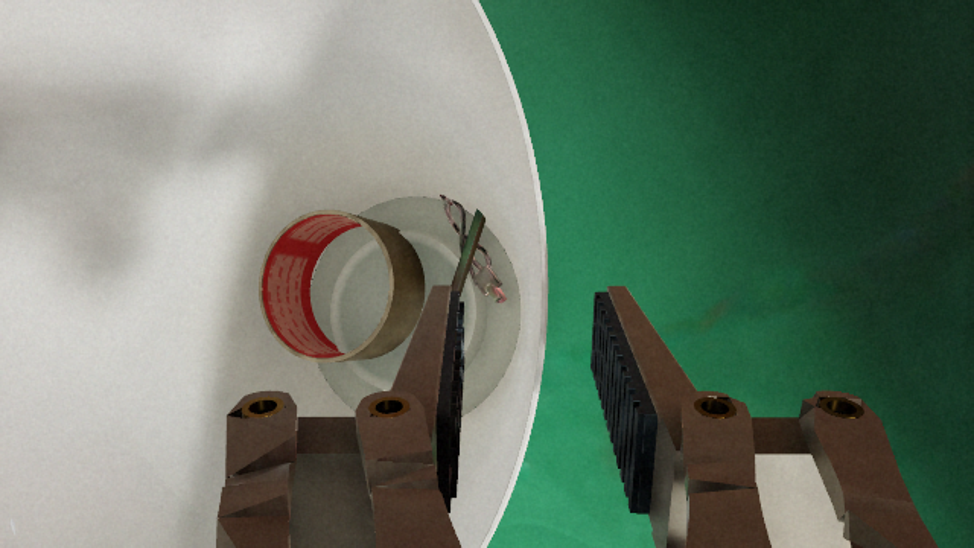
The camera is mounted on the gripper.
Q1. In the wrist cam, what up/down offset separates the end effector's pointing axis from pixel <428, 26>?
A1. 6.1 cm up

Q2. how far ahead along the gripper direction is pixel <127, 236>
A2. roughly 19.2 cm

Q3. Calculate the end-effector-frame translation, excluding approach, that aligns the gripper with pixel <452, 25>.
A3. 1.9 cm to the left, 6.3 cm up

